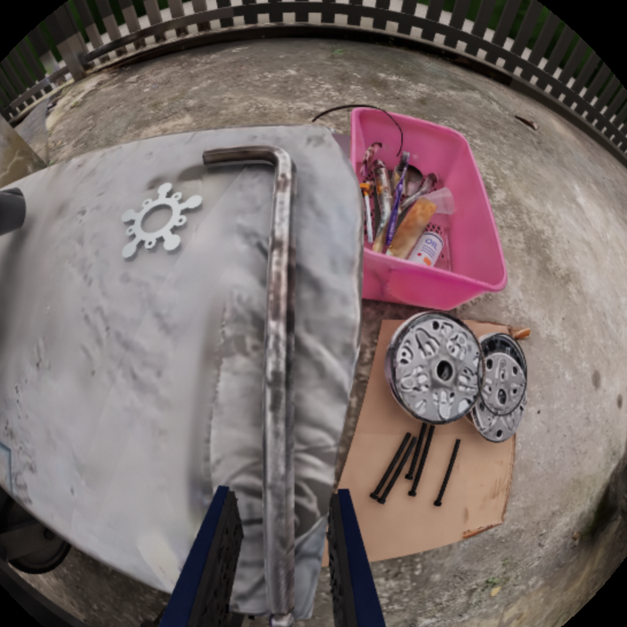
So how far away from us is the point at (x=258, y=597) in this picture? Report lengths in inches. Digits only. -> 3.0
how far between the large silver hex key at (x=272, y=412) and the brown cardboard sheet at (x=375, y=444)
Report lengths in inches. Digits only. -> 11.0
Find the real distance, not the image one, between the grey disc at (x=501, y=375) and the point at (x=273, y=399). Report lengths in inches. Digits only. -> 13.5
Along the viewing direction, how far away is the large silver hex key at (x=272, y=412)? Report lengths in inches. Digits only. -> 3.8
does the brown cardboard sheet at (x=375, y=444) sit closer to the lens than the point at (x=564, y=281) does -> Yes.
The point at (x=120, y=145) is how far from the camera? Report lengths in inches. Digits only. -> 6.6
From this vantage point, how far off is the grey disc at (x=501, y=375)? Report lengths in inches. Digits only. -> 12.0
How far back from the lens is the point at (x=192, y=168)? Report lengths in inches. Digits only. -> 6.0
